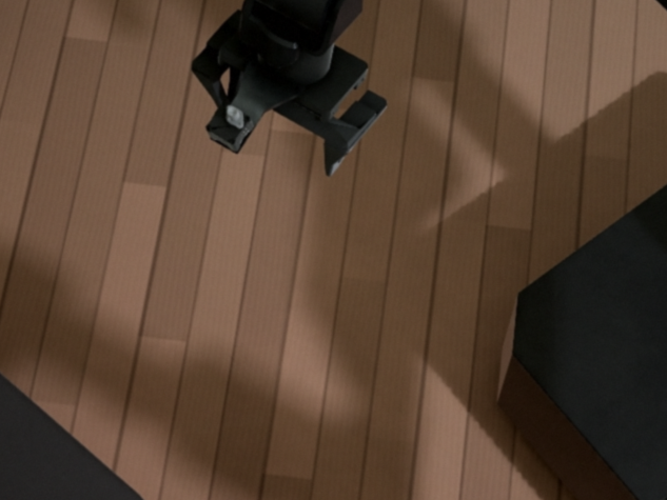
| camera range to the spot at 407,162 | 244 centimetres. |
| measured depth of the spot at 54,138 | 245 centimetres. |
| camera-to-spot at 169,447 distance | 225 centimetres. |
